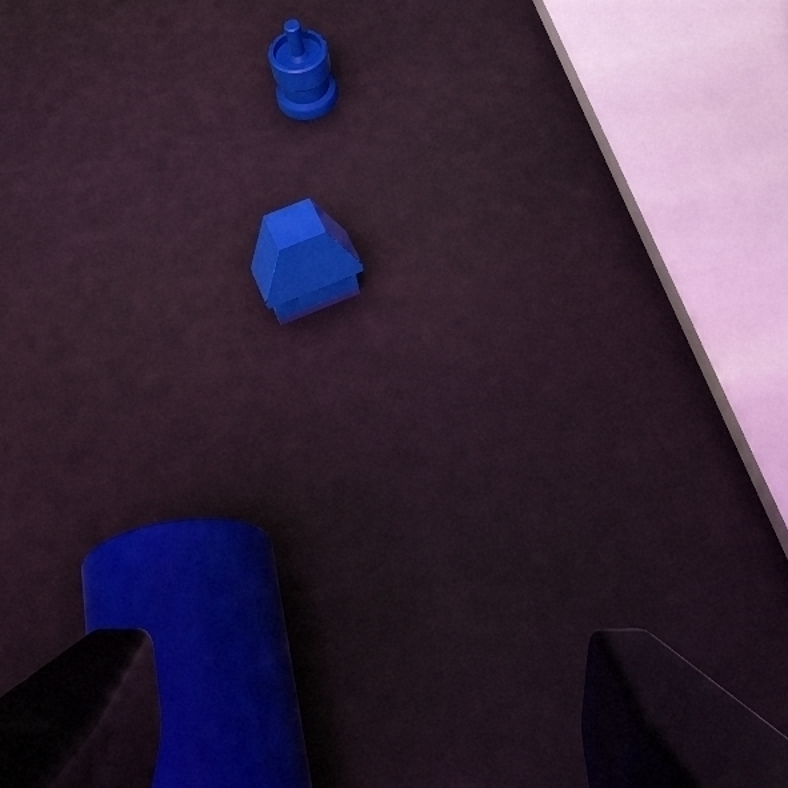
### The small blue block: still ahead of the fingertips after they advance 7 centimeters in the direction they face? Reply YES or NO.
YES

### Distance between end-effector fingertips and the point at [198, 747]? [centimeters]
7.6 centimeters

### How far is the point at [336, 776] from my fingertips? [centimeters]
10.3 centimeters

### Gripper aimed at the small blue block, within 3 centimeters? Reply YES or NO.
YES

